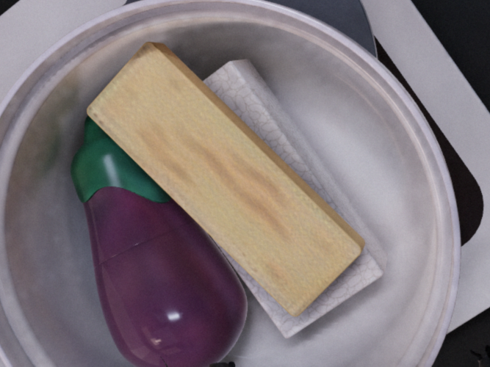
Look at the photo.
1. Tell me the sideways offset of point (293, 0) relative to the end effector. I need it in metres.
Just about 0.013 metres left.
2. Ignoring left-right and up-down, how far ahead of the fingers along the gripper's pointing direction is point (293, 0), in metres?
That'd be 0.075 metres.
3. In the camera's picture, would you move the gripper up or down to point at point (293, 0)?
Camera frame says up.
